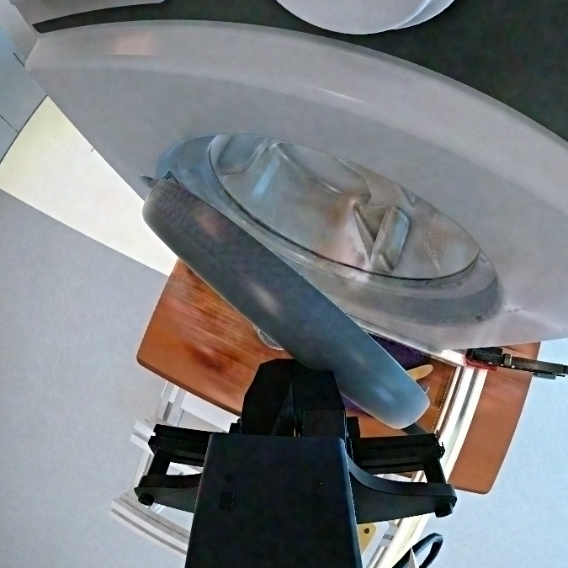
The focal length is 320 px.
Which side of the fingers is point (431, 244) on, and how far over? Answer: For point (431, 244): 5.1 inches right.
Which way should you move, and how far in each direction, so you point directly at the washing machine door at (171, 207)? Answer: Needs 2.2 inches left and 2.7 inches up to point at the washing machine door at (171, 207).
how much do i slide the jaws over and up or down so they're lined up on point (283, 40) Answer: 0.1 inches left and 5.1 inches up in the gripper frame.
Is the gripper lined up with point (494, 265) to within 2 inches? Answer: no
please estimate depth for the washing machine door at (171, 207) Answer: I'd say 5.2 inches.
fingertips to point (283, 40), forward component along the gripper's pointing direction only? Answer: 0.3 inches forward.
